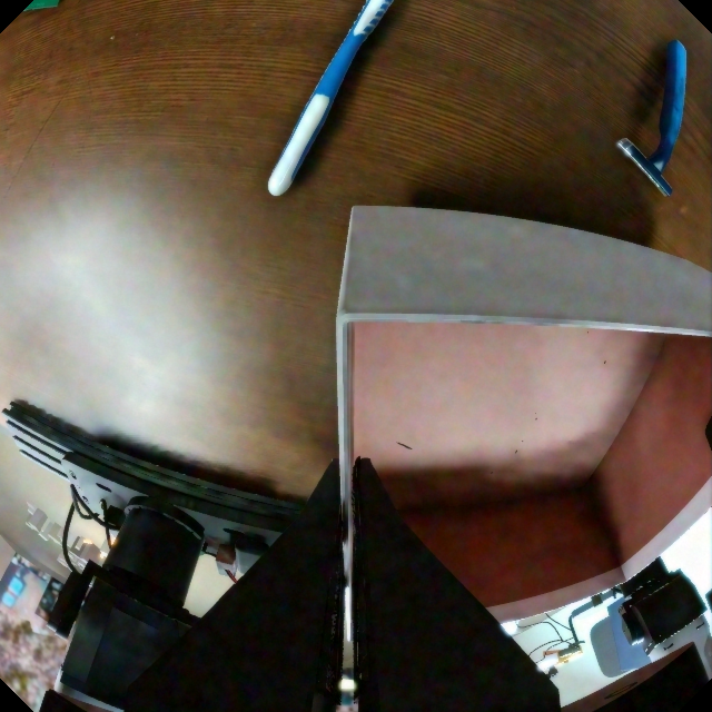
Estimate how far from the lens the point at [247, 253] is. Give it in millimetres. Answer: 144 mm.
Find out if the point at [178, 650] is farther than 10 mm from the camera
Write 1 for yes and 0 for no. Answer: 1
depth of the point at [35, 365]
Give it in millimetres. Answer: 176 mm.
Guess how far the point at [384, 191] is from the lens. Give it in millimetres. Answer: 131 mm.
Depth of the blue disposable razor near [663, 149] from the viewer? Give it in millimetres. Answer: 90 mm.
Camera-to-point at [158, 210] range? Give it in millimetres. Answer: 131 mm.
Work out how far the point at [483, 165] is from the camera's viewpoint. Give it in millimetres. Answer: 123 mm.
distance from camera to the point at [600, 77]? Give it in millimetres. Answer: 91 mm.
